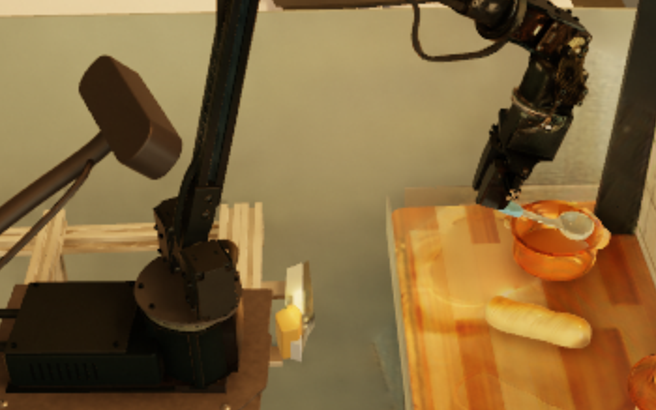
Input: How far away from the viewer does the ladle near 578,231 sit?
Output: 42.8 in
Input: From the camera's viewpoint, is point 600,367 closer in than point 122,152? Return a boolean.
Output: False
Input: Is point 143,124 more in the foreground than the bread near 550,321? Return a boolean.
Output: True
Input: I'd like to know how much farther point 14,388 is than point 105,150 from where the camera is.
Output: 11.8 in
